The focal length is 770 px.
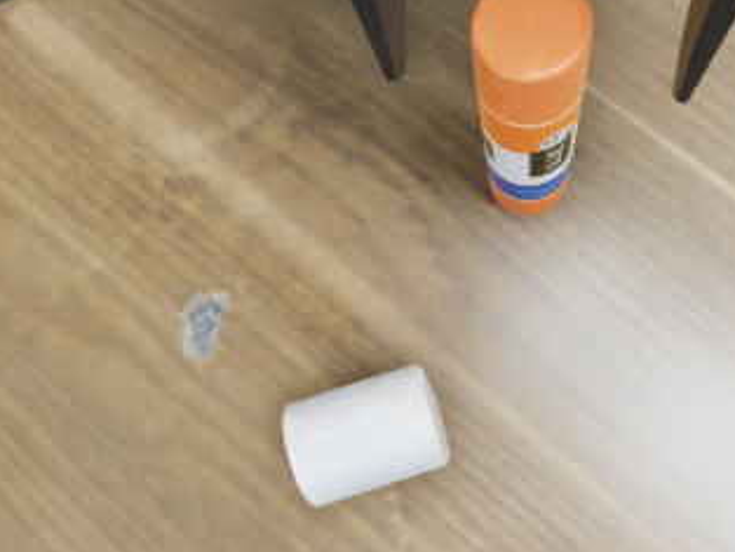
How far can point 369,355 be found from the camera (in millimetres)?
267

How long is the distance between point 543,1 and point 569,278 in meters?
0.113

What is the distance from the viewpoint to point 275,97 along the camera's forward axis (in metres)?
0.294

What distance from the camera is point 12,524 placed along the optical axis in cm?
28.0

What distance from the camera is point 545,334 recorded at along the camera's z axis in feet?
0.840

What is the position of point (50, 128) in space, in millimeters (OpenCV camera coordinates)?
(-121, -57, 311)

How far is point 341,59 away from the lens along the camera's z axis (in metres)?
0.292

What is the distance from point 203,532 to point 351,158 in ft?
0.462

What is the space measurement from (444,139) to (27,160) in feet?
0.533

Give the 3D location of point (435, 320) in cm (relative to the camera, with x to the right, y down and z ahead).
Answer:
(2.5, 1.6, 26.5)

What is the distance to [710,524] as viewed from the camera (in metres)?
0.233

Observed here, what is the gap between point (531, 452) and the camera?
0.249m

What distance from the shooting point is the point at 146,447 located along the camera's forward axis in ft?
0.906
